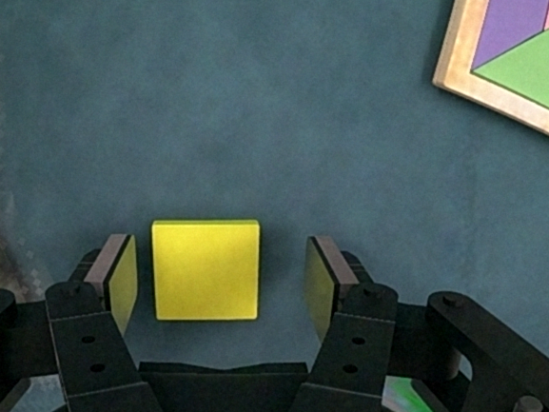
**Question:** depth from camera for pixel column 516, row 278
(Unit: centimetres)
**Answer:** Approx. 19.0 cm

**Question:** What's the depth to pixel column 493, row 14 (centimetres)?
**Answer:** Approx. 14.9 cm

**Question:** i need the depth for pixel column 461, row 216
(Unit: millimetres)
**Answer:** Approx. 178 mm

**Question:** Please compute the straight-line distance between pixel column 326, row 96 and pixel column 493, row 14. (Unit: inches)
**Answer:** Approx. 2.6 in

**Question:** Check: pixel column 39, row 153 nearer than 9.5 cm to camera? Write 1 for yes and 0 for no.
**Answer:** 0

